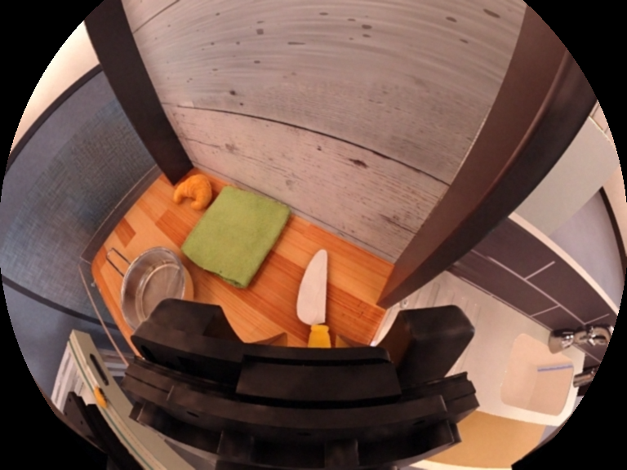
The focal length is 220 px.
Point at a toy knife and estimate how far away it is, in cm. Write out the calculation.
Location: (312, 307)
Edge pixels: (298, 299), (325, 298)
Apparent size = √((325 - 298)² + (299 - 298)²) = 27 px
Actual size ≈ 2.5 cm
Distance from the camera = focal length × actual size / apparent size = 220 × 2.5 / 27 = 20.4 cm
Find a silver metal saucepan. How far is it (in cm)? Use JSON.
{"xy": [148, 270], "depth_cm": 20.8}
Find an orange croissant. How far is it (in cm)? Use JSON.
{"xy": [193, 187], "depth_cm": 24.8}
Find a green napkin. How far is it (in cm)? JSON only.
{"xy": [237, 250], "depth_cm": 21.6}
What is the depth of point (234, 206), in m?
0.24
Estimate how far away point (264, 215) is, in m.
0.23
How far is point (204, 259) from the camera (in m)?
0.21
